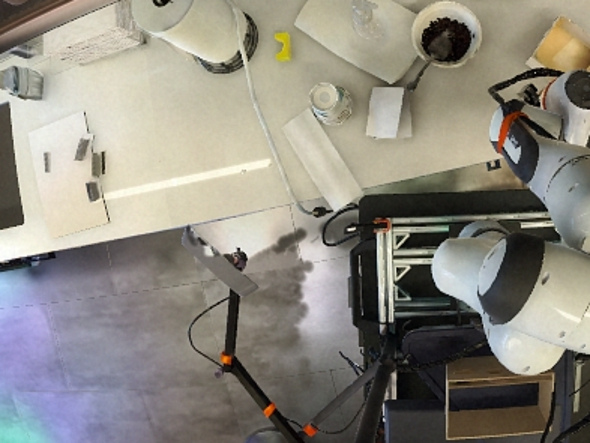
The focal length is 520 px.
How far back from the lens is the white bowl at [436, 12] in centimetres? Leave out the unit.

106.6

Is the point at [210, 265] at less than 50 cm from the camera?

No.

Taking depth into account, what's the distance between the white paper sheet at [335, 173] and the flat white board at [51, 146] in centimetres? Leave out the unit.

81.9

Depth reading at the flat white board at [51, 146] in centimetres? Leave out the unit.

137.3

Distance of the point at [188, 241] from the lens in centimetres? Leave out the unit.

92.2

